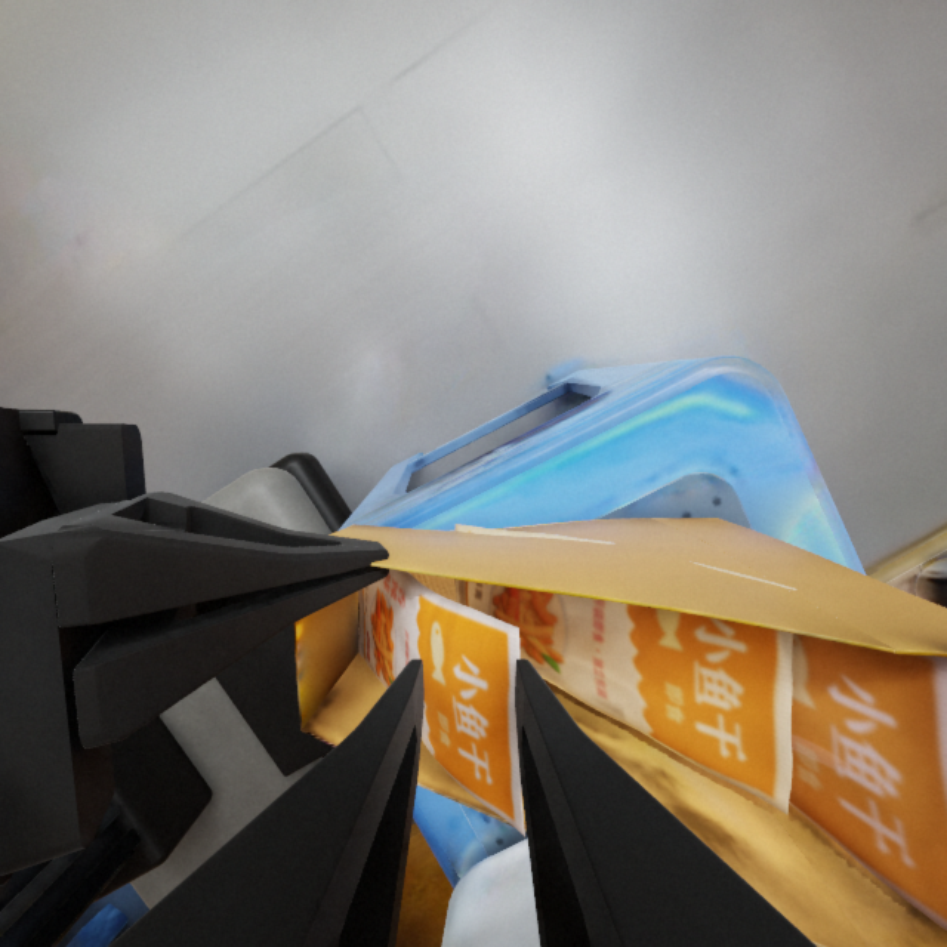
Q: Does the light blue plastic stool at pixel (650, 420) lie closer than 10 centimetres to the tips of the claw?
(A) No
(B) Yes
A: A
Q: Is the spot at (336, 579) still farther away than 6 centimetres along the line the tool tip is pointing?
(A) No
(B) Yes
A: A
Q: Measured only along the gripper's pointing direction, how far away from the fingertips is the spot at (611, 563)?
(A) 2 centimetres
(B) 3 centimetres
A: B
Q: State whether the spot at (336, 579) appears left or right of the gripper.
(A) left
(B) right
A: A
Q: How far forward along the gripper's pointing direction does the spot at (450, 703) sit relative to the gripper's fingertips, in cm? Round it.
A: 1 centimetre
